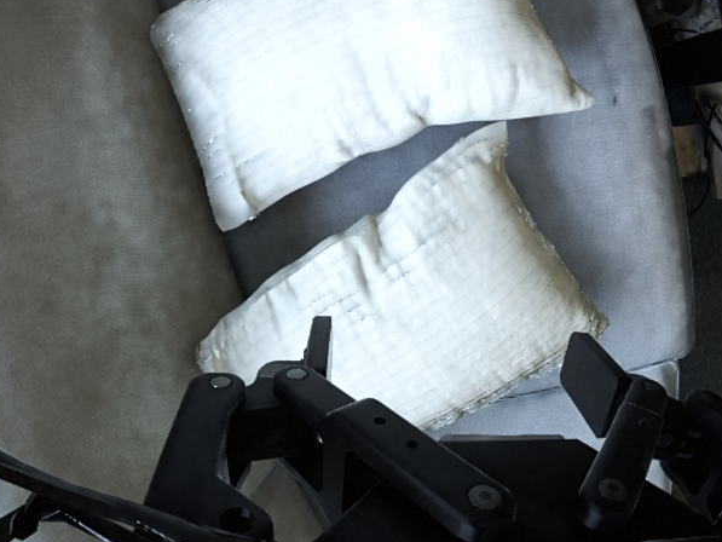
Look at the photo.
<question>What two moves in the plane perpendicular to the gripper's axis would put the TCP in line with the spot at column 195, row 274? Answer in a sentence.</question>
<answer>The gripper should go 0.227 m left and 0.089 m down.</answer>
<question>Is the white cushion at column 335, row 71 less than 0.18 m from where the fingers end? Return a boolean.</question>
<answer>false</answer>
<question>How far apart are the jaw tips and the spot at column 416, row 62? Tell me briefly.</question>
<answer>roughly 0.296 m</answer>
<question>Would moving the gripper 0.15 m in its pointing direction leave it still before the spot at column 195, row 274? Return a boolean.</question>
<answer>true</answer>
